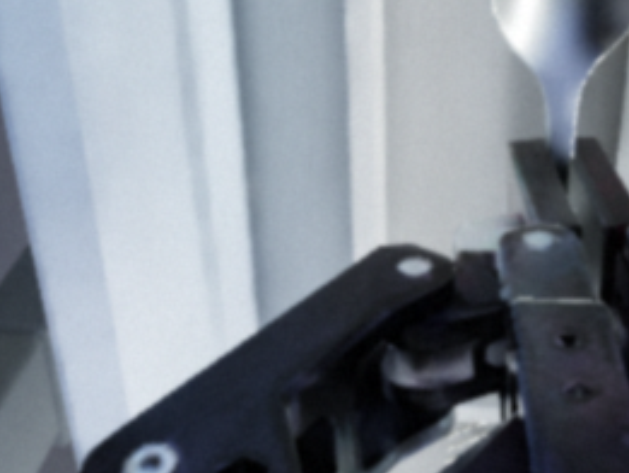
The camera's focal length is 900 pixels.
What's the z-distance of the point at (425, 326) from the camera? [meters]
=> Depth: 0.121m.
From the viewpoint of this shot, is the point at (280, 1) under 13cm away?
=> no
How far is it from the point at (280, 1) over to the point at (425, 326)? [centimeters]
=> My estimate is 17.0cm.
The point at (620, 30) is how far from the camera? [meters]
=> Close to 0.151m.
